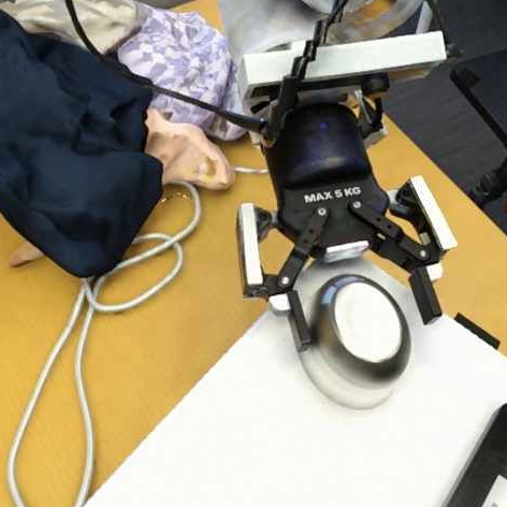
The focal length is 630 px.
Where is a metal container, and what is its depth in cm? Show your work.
Position in the image: (359, 373)
Endpoints: (309, 297), (396, 383)
Size in the image = √((396 - 309)² + (383 - 297)²) = 122 px
True size ≈ 8.2 cm
Depth = focal length · true size / size in the image = 630 · 8.2 / 122 = 42.3 cm
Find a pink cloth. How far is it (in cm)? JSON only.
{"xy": [182, 160], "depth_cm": 68.1}
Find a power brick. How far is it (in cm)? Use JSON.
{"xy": [506, 474], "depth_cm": 38.8}
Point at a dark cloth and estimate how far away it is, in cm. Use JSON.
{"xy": [82, 204], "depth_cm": 57.0}
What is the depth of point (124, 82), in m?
0.640
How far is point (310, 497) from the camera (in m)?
0.396
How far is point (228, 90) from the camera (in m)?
0.725
